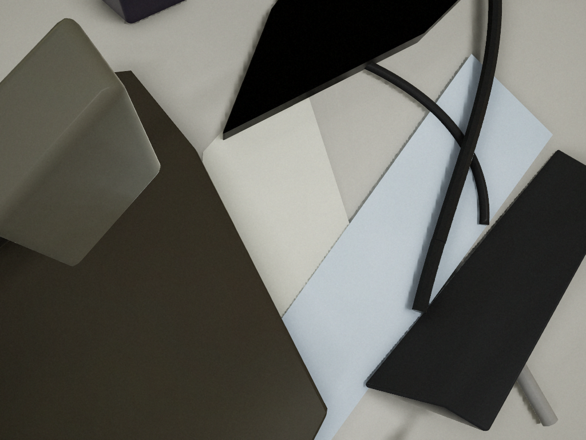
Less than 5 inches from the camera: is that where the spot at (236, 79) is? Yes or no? no
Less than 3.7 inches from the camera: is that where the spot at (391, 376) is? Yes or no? no
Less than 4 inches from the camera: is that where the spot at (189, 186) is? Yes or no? no
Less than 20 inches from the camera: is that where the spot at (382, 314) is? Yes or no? yes
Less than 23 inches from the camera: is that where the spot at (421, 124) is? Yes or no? yes
